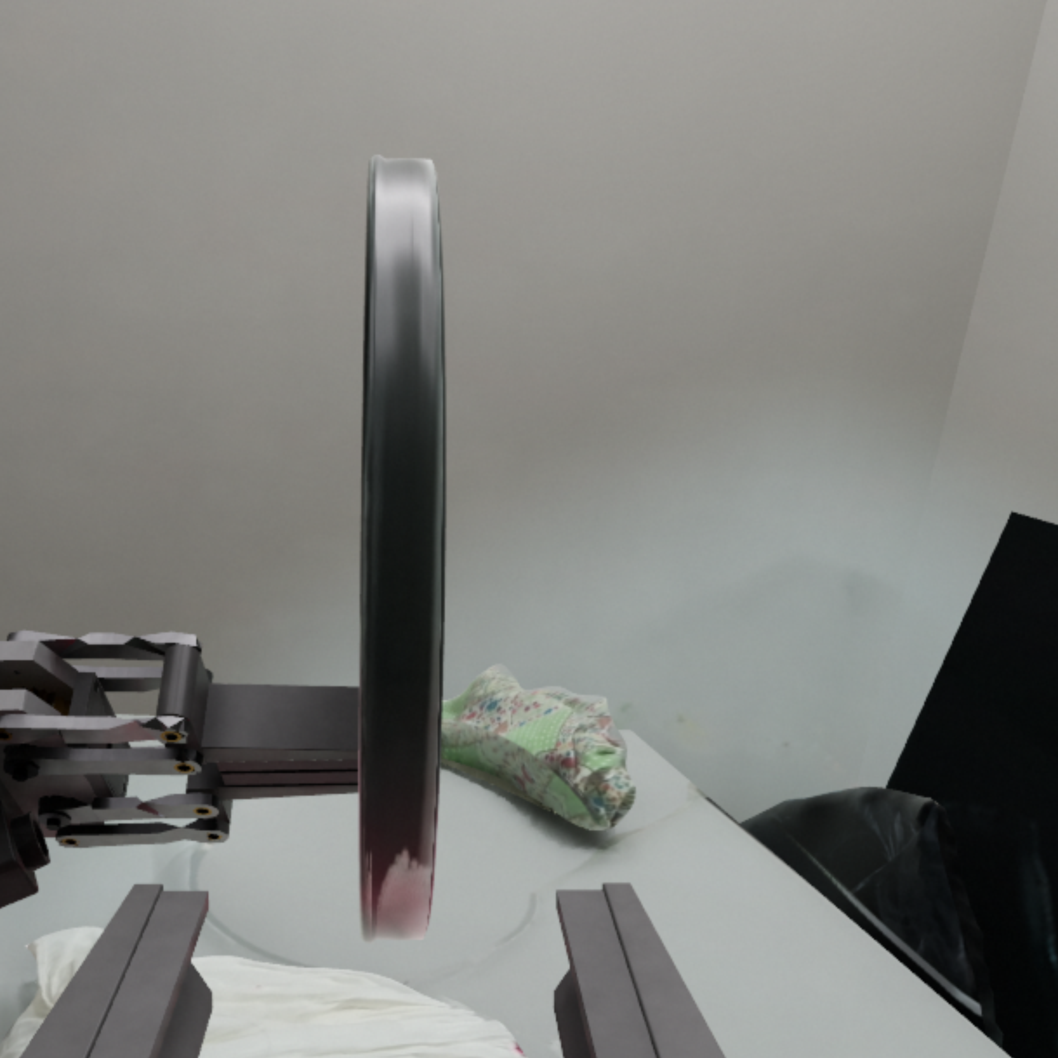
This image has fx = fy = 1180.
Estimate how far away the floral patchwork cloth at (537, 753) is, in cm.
89.8
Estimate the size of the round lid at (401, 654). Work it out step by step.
Physical size ≈ 16.3 cm
Edge pixels: (399, 939), (406, 158)
Size in the image = √((406 - 399)² + (939 - 158)²) = 781 px
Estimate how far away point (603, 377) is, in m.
1.409
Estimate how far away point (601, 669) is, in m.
1.508
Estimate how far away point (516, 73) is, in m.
1.290
